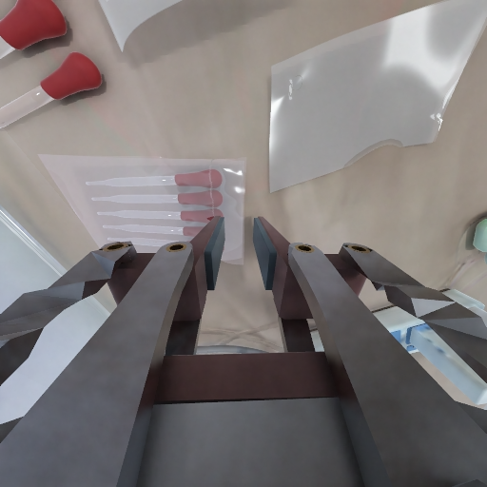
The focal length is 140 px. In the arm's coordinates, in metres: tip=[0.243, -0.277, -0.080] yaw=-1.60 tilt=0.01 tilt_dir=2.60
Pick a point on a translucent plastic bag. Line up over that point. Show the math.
Translucent plastic bag: pixel (398, 73)
Going straight down, the gripper lands at: (239, 224)
Offset right in the image ≈ 0.111 m
Offset up in the image ≈ 0.107 m
Image right, in the arm's axes = (cos(yaw), sin(yaw)) = (cos(-1.60), sin(-1.60)) = (-0.029, -1.000)
Image up, in the arm's axes = (-sin(yaw), cos(yaw)) = (1.000, -0.029)
Move = offset right × image right + offset up × image up = 0.111 × (-0.029, -1.000) + 0.107 × (1.000, -0.029) = (0.104, -0.114) m
New position = tip + move = (0.243, -0.277) + (0.104, -0.114) = (0.347, -0.391) m
Length of the move = √(0.104² + (-0.114)²) = 0.154 m
Lined up before moving (within 0.02 m)? 0.154 ≥ 0.02, so no
